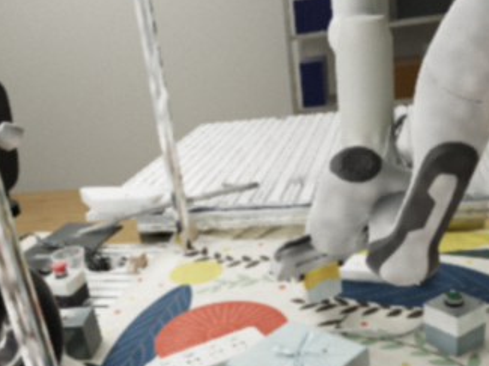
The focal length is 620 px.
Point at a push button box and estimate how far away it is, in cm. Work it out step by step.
Position in the image: (465, 318)
Endpoints: (453, 356), (456, 290)
Size in pixels = √((456 - 453)² + (356 - 290)²) = 66 px
Real size ≈ 10.4 cm
Distance from the camera = focal length · real size / size in pixels = 620 · 10.4 / 66 = 97.7 cm
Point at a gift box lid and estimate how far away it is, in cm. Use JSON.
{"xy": [286, 362], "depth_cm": 89.5}
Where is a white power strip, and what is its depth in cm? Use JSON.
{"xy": [197, 362], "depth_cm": 101.2}
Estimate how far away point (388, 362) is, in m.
0.98
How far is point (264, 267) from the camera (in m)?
1.38
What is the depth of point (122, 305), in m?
1.31
